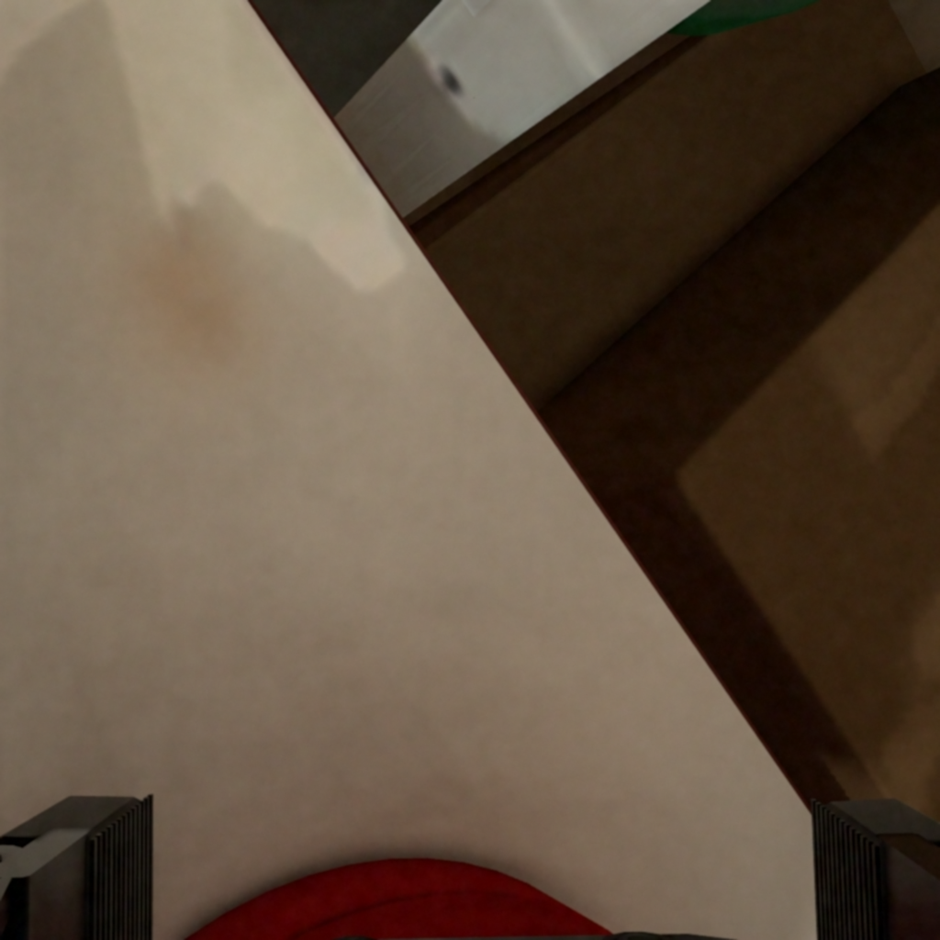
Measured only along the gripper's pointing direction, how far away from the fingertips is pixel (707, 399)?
19.6 cm ahead.

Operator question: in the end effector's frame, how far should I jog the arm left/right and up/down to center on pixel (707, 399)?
Shift 7.1 cm to the right and 8.1 cm up.

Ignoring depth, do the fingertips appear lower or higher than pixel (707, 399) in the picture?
The fingertips are lower in the picture.

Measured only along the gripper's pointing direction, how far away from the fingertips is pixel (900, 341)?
20.6 cm ahead.

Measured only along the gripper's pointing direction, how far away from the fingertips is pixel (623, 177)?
33.5 cm ahead.

